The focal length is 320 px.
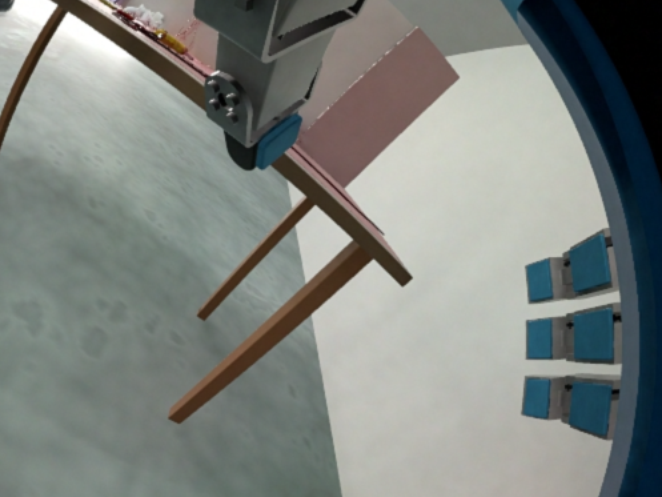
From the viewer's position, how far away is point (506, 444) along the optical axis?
72.0 centimetres

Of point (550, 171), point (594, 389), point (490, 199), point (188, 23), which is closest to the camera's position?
point (594, 389)

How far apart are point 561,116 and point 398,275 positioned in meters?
1.65

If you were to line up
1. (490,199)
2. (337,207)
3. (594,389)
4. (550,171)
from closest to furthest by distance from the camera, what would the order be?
1. (594,389)
2. (337,207)
3. (550,171)
4. (490,199)

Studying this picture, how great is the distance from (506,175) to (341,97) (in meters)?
1.03

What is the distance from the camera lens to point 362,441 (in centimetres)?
109.4

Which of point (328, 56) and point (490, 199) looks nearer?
point (328, 56)

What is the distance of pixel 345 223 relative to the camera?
49.5 cm

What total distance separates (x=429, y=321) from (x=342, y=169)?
0.73 metres

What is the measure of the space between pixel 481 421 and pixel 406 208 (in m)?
1.42

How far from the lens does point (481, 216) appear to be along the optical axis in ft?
4.75

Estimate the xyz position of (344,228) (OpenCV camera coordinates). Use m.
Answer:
(0.021, -0.031, 0.499)

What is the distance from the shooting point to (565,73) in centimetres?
2.4

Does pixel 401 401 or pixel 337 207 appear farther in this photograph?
pixel 401 401

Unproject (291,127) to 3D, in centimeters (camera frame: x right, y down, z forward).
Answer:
(-1.4, -4.4, 10.9)

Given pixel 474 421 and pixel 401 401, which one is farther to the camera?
pixel 401 401

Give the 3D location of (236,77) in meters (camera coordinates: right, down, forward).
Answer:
(-0.025, -0.048, 0.076)

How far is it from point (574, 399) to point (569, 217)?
1.27 metres

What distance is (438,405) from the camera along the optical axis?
988mm

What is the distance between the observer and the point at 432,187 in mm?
1940

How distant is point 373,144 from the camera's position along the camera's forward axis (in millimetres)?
1033

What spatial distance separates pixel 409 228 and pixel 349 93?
1052 mm

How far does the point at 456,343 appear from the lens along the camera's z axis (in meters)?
1.12
